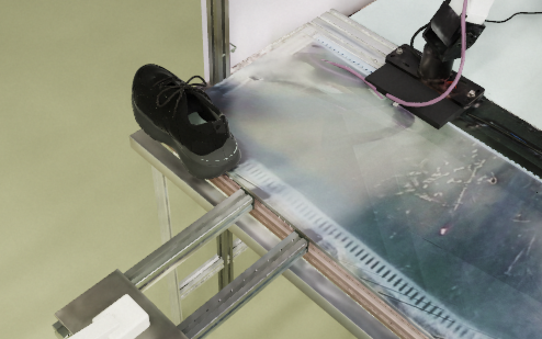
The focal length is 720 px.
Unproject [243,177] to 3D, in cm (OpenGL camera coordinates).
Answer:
(-4.8, -1.3, -123.4)

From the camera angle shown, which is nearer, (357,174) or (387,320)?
(387,320)

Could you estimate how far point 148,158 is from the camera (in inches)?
51.11

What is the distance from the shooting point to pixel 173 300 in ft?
5.884

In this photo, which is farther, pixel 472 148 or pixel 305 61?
pixel 305 61

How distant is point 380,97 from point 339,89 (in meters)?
0.080

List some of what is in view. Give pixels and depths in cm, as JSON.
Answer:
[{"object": "black shoe", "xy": [205, 142], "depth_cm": 117.3}]

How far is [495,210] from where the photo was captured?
120.5 centimetres

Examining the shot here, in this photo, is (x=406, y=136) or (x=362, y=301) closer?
(x=362, y=301)

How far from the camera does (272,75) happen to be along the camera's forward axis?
4.651ft

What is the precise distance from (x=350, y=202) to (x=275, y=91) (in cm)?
30.0

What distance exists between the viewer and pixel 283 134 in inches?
51.46

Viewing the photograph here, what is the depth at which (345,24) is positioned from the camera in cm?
155.4

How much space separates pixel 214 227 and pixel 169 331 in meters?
0.195

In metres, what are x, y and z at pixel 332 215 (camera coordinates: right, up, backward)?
(0.102, -0.075, -1.185)

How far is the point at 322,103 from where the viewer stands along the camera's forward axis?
1367 mm

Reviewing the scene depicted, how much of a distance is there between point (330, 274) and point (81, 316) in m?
0.385

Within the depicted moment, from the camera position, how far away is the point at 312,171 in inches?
49.14
